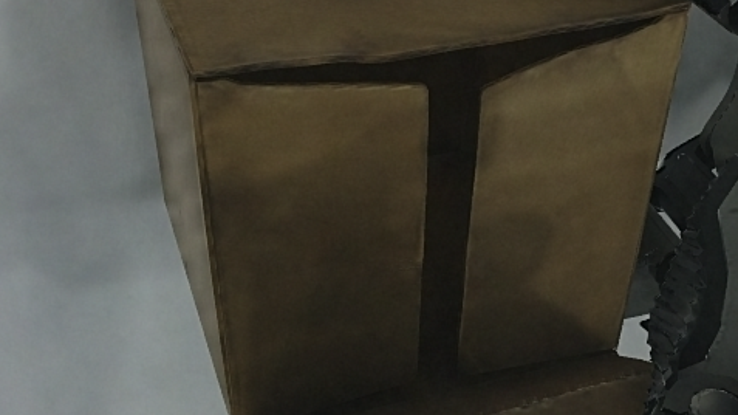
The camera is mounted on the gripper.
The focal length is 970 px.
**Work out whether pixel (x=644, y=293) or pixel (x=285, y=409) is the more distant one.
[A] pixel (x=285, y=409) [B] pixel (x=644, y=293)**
B

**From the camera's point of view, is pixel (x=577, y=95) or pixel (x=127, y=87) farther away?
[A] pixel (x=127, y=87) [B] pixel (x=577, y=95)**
A

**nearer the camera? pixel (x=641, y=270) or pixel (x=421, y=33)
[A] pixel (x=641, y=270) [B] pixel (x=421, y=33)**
B

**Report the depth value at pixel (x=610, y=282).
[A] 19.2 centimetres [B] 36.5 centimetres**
A

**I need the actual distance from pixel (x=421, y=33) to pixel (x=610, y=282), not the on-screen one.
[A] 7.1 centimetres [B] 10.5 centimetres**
A

